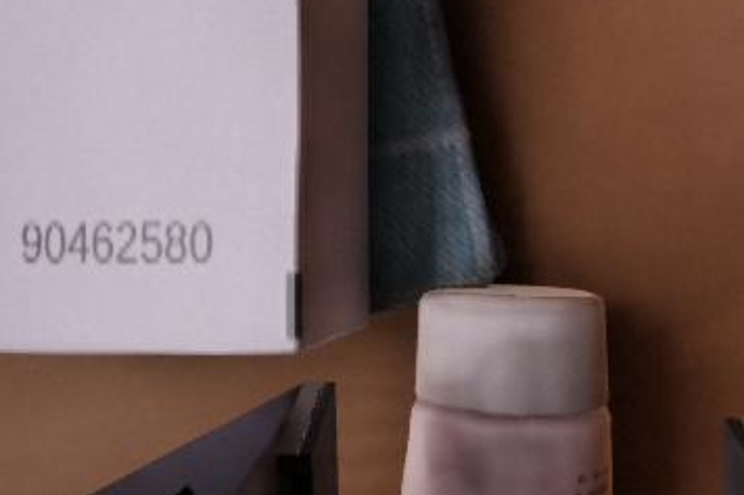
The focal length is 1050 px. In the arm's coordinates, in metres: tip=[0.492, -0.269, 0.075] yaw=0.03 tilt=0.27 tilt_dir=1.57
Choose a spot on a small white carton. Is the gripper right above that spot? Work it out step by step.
Small white carton: pixel (111, 138)
Where the gripper would land: (522, 468)
Gap right in the image ~ -0.059 m
Gap up in the image ~ 0.048 m
Image right, in the arm's axes = (cos(yaw), sin(yaw)) = (cos(0.03), sin(0.03)) = (1.000, 0.030)
Image up, in the arm's axes = (-sin(yaw), cos(yaw)) = (-0.030, 1.000)
Move = gap right * image right + gap up * image up = -0.059 * (1.000, 0.030) + 0.048 * (-0.030, 1.000) = (-0.060, 0.046) m
Goal = tip + move = (0.492, -0.269) + (-0.060, 0.046) = (0.432, -0.223) m
Distance to move = sqrt((-0.060)**2 + 0.046**2) = 0.076 m
Lined up (within 0.02 m)? 0.076 >= 0.02, so no
